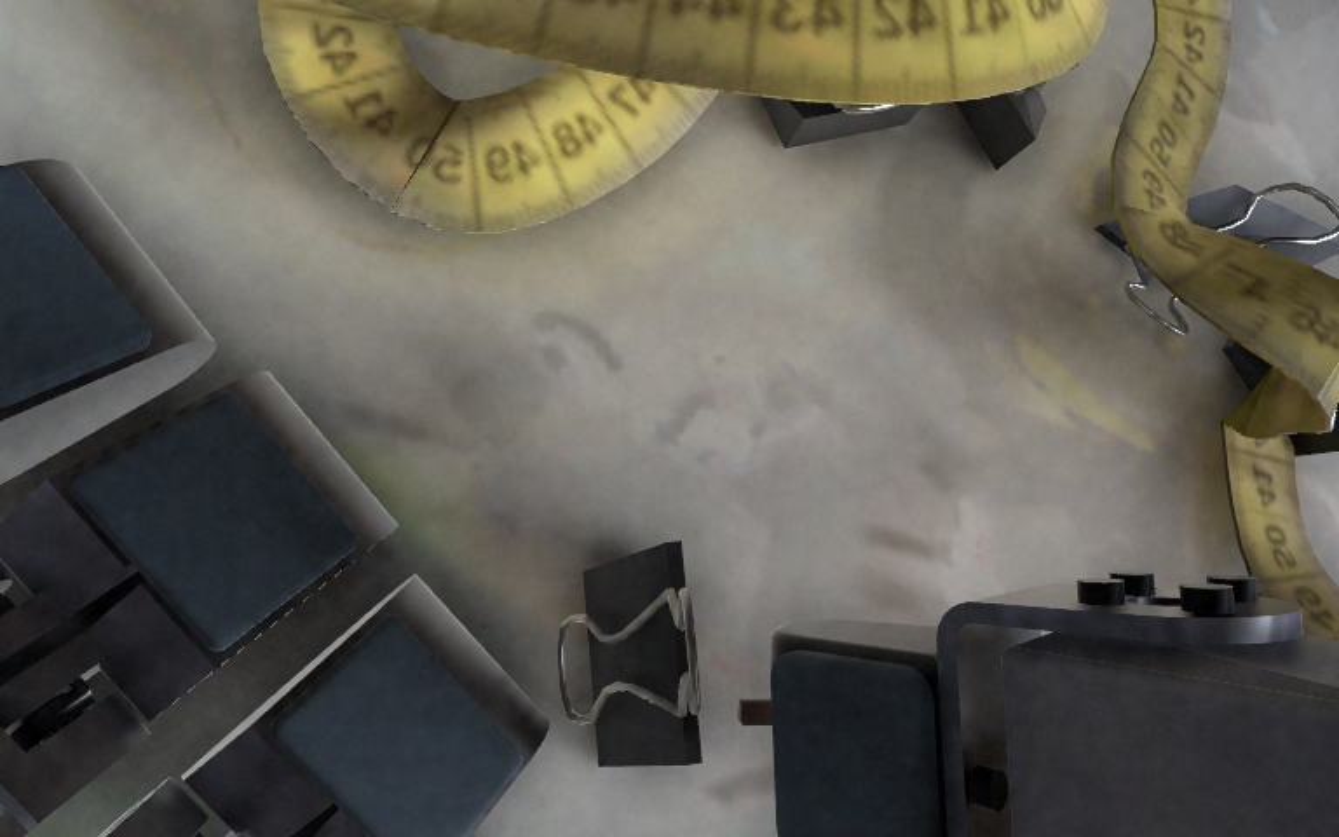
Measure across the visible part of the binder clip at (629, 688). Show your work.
True span ≈ 2.6 cm
Edge pixels: (618, 560), (637, 765)
Apparent span = √((637 - 618)² + (765 - 560)²) = 206 px
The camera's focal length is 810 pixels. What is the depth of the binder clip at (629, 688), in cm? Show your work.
Depth = focal length · true span / apparent span = 810 · 2.6 / 206 = 10.2 cm
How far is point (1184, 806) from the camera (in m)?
0.061
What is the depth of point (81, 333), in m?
0.081
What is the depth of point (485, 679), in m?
0.093
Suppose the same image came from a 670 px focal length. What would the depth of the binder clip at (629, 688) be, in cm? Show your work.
Depth = focal length · true span / apparent span = 670 · 2.6 / 206 = 8.5 cm
